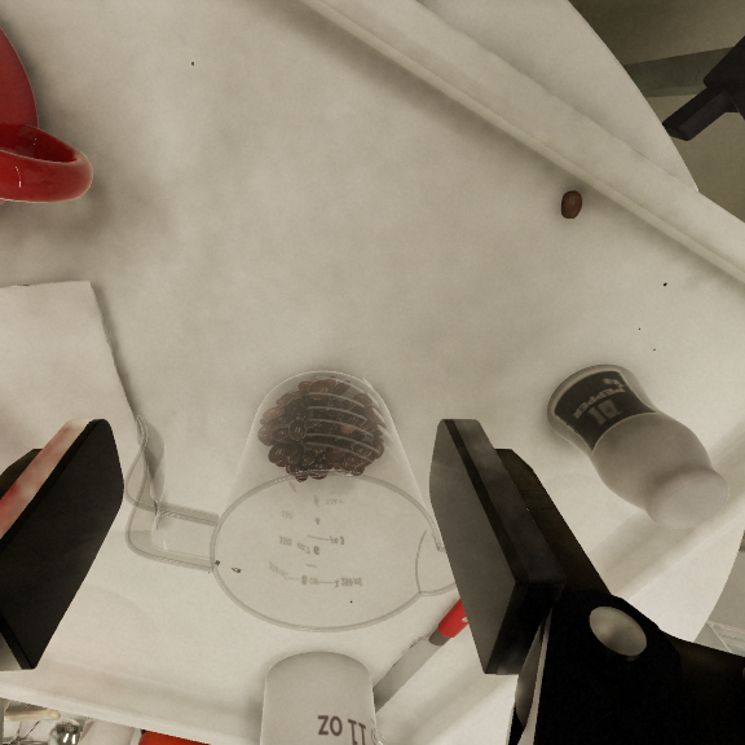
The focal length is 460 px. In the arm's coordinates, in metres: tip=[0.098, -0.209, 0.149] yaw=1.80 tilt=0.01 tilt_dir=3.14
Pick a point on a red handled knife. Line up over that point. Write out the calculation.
Red handled knife: at (445, 627)
Where the gripper would land: (297, 281)
Offset right in the image ≈ 0.092 m
Offset up in the image ≈ -0.235 m
Image right, in the arm's axes = (cos(yaw), sin(yaw)) = (cos(1.80), sin(1.80)) = (-0.227, 0.974)
Image up, in the arm's axes = (-sin(yaw), cos(yaw)) = (-0.974, -0.227)
Move = offset right · image right + offset up · image up = 0.092 · (-0.227, 0.974) + (-0.235) · (-0.974, -0.227) = (0.208, 0.143) m
Target = tip + move = (0.098, -0.209) + (0.208, 0.143) = (0.306, -0.066) m
Length of the move = √(0.208² + 0.143²) = 0.252 m
Already lined up (within 0.02 m)? 0.252 ≥ 0.02, so no
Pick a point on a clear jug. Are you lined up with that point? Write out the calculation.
Clear jug: at (294, 552)
Where the gripper would land: (297, 281)
Offset right in the image ≈ -0.003 m
Offset up in the image ≈ -0.110 m
Image right, in the arm's axes = (cos(yaw), sin(yaw)) = (cos(1.80), sin(1.80)) = (-0.227, 0.974)
Image up, in the arm's axes = (-sin(yaw), cos(yaw)) = (-0.974, -0.227)
Move = offset right · image right + offset up · image up = -0.003 · (-0.227, 0.974) + (-0.110) · (-0.974, -0.227) = (0.108, 0.022) m
Target = tip + move = (0.098, -0.209) + (0.108, 0.022) = (0.206, -0.187) m
Length of the move = √(0.108² + 0.022²) = 0.110 m
Lined up (within 0.02 m)? 0.110 ≥ 0.02, so no
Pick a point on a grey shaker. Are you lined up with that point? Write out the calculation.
Grey shaker: at (618, 406)
Where the gripper would land: (297, 281)
Offset right in the image ≈ 0.138 m
Offset up in the image ≈ -0.048 m
Image right, in the arm's axes = (cos(yaw), sin(yaw)) = (cos(1.80), sin(1.80)) = (-0.227, 0.974)
Image up, in the arm's axes = (-sin(yaw), cos(yaw)) = (-0.974, -0.227)
Move = offset right · image right + offset up · image up = 0.138 · (-0.227, 0.974) + (-0.048) · (-0.974, -0.227) = (0.015, 0.145) m
Target = tip + move = (0.098, -0.209) + (0.015, 0.145) = (0.113, -0.064) m
Length of the move = √(0.015² + 0.145²) = 0.146 m
Lined up (within 0.02 m)? 0.146 ≥ 0.02, so no
